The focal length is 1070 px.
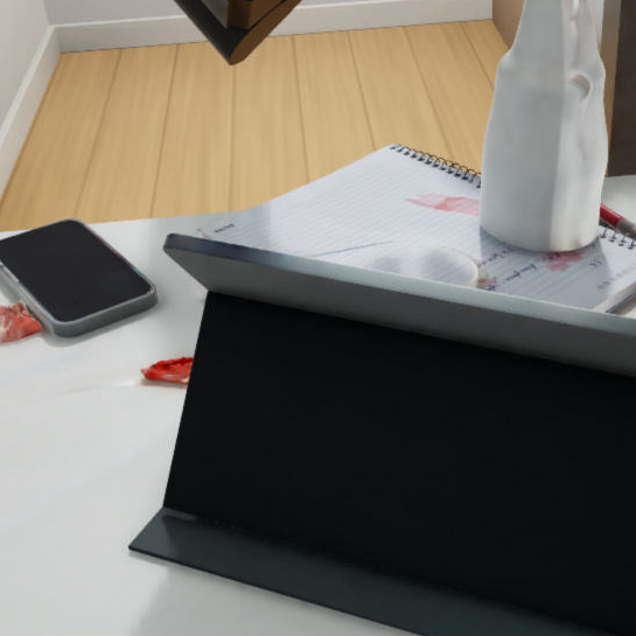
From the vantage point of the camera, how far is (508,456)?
49.9 centimetres

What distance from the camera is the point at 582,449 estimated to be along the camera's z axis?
19.12 inches

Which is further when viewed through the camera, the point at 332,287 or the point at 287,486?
the point at 287,486

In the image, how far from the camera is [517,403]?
0.50 meters

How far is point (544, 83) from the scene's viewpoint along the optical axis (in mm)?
697

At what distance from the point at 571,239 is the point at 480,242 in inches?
2.65

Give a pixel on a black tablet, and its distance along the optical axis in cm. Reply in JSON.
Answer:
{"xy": [460, 535], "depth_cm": 50.4}

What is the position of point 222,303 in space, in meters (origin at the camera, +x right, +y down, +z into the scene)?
(-0.050, -0.007, 0.571)

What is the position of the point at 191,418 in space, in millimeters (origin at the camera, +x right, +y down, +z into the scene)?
(-66, 53, 570)

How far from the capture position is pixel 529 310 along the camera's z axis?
0.45m

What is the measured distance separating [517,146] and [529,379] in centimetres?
27.1

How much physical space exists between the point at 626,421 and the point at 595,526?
1.98 inches

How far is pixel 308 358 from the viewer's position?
21.54 inches

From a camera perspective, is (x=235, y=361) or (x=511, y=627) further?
(x=235, y=361)

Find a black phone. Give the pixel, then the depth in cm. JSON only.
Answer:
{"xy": [63, 279], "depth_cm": 78.4}

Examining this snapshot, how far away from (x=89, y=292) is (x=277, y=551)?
0.30 metres

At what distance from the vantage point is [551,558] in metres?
0.48

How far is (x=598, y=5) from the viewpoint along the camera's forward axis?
2.42 meters

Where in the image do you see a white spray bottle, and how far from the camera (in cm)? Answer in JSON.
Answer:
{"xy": [539, 162], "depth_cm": 72.1}

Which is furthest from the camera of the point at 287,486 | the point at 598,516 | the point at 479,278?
the point at 479,278
